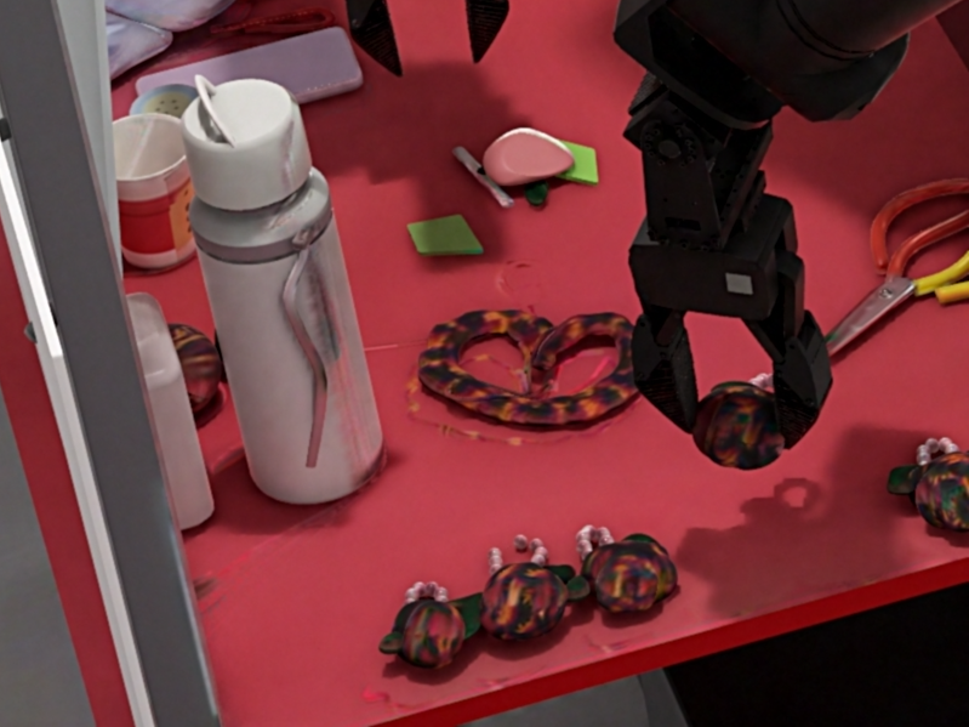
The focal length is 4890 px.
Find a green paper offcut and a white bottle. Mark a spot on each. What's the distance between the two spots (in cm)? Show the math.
Green paper offcut: at (440, 242), depth ~ 312.0 cm
White bottle: at (283, 255), depth ~ 283.1 cm
Difference across the image ~ 9.7 cm
Depth difference = 312.0 - 283.1 = 28.9 cm
Straight-line distance = sqrt(difference across the image**2 + depth difference**2) = sqrt(9.7**2 + 28.9**2) = 30.5 cm
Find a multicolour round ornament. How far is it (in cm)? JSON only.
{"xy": [513, 608], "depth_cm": 278.6}
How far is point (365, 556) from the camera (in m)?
2.889
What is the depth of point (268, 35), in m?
3.348
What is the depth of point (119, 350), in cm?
258.6
